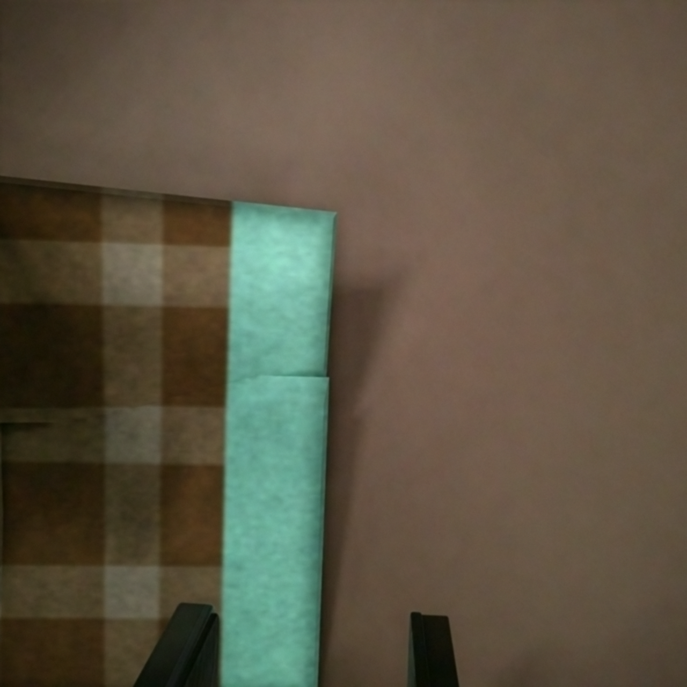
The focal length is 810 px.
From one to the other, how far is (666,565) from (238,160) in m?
0.159

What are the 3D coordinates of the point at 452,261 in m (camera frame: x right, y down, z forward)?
(0.030, -0.023, 0.224)

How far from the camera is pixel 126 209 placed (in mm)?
183

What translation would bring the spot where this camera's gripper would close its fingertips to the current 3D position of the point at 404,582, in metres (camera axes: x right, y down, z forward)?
(0.022, 0.002, 0.059)

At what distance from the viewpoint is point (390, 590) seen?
0.707ft

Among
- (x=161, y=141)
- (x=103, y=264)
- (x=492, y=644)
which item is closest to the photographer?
(x=103, y=264)

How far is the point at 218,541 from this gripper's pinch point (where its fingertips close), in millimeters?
54

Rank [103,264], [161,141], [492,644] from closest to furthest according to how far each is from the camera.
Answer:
[103,264] → [492,644] → [161,141]

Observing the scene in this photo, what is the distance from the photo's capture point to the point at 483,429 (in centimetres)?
21.8

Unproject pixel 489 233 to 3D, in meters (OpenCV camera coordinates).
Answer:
(0.040, -0.030, 0.224)

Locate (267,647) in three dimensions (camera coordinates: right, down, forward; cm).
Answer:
(-1.9, 7.7, 20.7)

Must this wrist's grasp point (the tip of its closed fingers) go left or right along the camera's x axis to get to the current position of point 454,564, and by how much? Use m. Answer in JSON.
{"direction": "right", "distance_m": 0.035}

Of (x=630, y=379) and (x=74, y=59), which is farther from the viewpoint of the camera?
(x=74, y=59)

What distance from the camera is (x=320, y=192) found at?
0.229 metres

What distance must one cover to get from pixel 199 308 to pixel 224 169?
0.057 m

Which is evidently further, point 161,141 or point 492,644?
point 161,141

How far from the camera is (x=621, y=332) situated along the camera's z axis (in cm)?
21.8

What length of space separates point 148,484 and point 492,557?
0.298 feet

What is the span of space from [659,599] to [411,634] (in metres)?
0.096

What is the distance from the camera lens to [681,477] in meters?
0.213

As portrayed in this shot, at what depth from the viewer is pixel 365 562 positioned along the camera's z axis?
0.217m

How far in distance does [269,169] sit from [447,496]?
4.06 inches

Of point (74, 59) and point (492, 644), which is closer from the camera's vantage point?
point (492, 644)

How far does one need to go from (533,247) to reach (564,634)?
102 mm

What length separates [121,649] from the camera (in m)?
0.204

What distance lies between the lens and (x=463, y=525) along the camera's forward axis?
0.216 m
